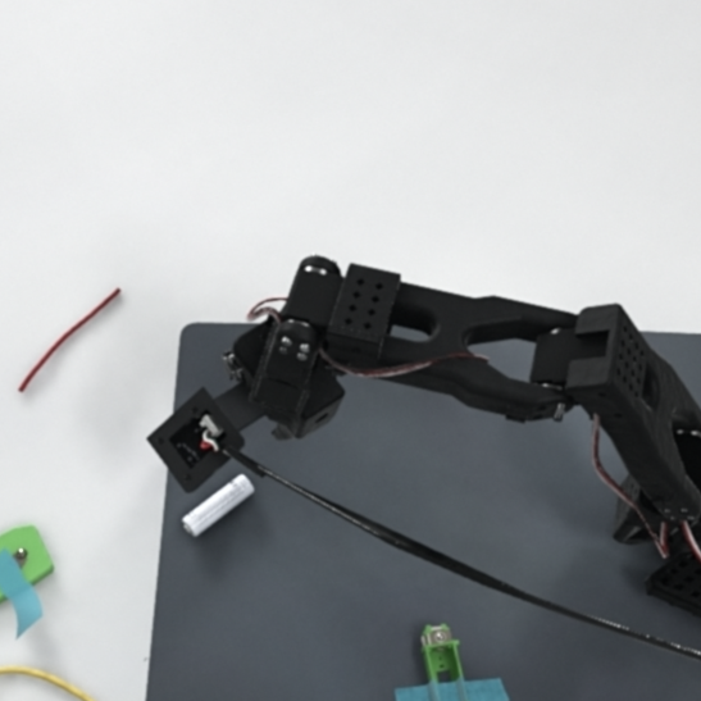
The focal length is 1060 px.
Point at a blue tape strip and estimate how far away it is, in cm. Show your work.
Position in the image: (472, 695)
Opposite edges: (396, 699), (503, 687)
Size in the image = sqrt((503 - 396)**2 + (699 - 687)**2) = 108 px
Actual size ~ 6.8 cm
Depth = focal length * actual size / size in the image = 1060 * 6.8 / 108 = 66.7 cm
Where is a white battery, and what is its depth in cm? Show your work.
Position in the image: (203, 519)
Opposite edges: (185, 530), (249, 481)
Size in the image = sqrt((249 - 185)**2 + (530 - 481)**2) = 81 px
Actual size ~ 5.1 cm
Depth = focal length * actual size / size in the image = 1060 * 5.1 / 81 = 66.7 cm
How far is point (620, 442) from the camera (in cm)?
54.9
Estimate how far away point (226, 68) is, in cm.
90.4
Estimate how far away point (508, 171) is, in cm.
87.3
